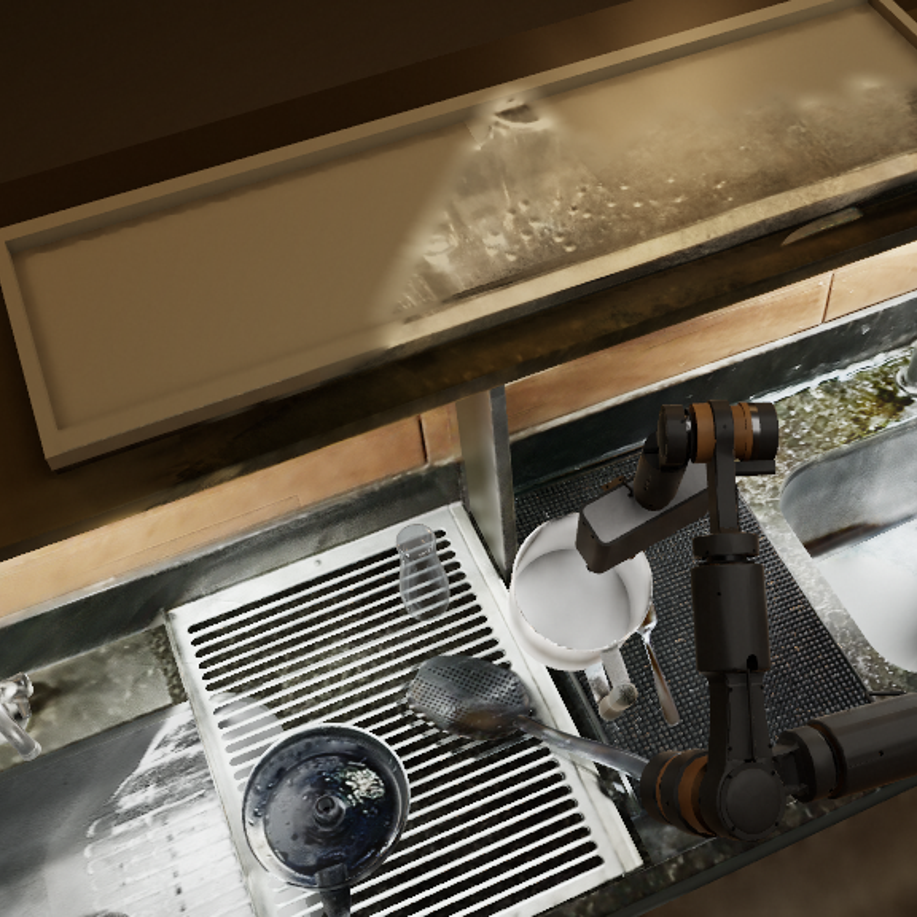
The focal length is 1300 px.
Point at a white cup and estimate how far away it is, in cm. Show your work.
Position in the image: (542, 616)
Edges: (506, 603), (640, 624)
Apparent size = sqrt((640 - 506)**2 + (624 - 603)**2) = 136 px
Actual size ~ 14.4 cm
Depth = focal length * actual size / apparent size = 1300 * 14.4 / 136 = 137.6 cm
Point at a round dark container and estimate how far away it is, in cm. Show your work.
Position in the image: (311, 795)
Edges: (275, 880), (373, 733)
Apparent size = sqrt((373 - 275)**2 + (880 - 733)**2) = 177 px
Actual size ~ 18.5 cm
Depth = focal length * actual size / apparent size = 1300 * 18.5 / 177 = 135.9 cm
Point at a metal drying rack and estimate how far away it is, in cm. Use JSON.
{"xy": [196, 694], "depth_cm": 151.8}
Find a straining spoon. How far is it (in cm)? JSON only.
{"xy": [479, 701], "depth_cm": 150.2}
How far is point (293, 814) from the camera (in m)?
1.427
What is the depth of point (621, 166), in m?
1.399
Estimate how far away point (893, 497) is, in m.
1.884
